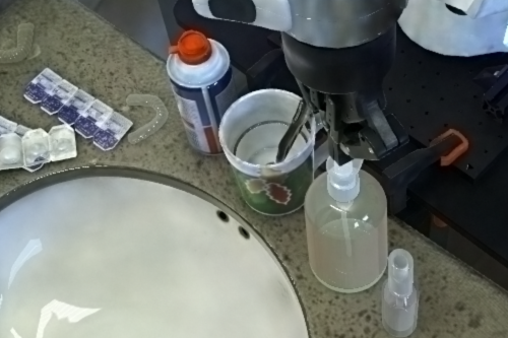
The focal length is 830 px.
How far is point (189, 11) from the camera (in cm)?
105.8
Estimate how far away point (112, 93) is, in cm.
98.3
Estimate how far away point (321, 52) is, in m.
0.513
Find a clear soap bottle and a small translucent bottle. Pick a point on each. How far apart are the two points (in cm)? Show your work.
Clear soap bottle: pixel (358, 240), depth ≈ 71.6 cm
Small translucent bottle: pixel (399, 313), depth ≈ 72.1 cm
Difference in the image plane ≈ 7.4 cm
Depth difference = 72.1 - 71.6 = 0.5 cm
Distance = sqrt(difference in the image plane^2 + depth difference^2) = sqrt(7.4^2 + 0.5^2) = 7.4 cm
